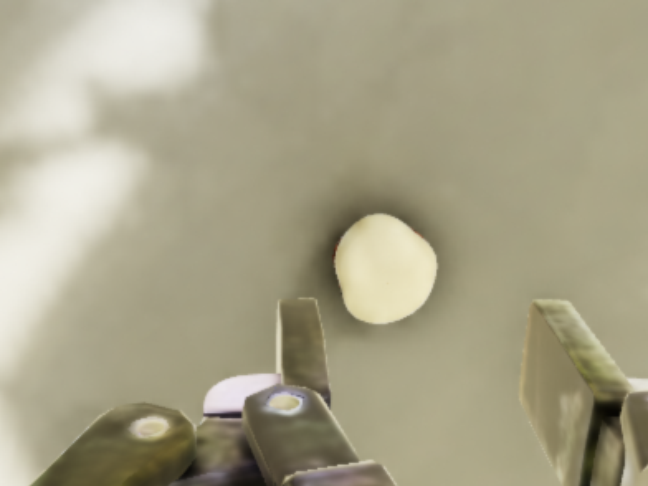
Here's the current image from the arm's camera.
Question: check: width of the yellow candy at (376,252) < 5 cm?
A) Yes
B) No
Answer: A)

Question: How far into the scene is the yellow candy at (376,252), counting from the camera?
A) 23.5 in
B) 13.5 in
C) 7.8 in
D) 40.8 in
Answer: C)

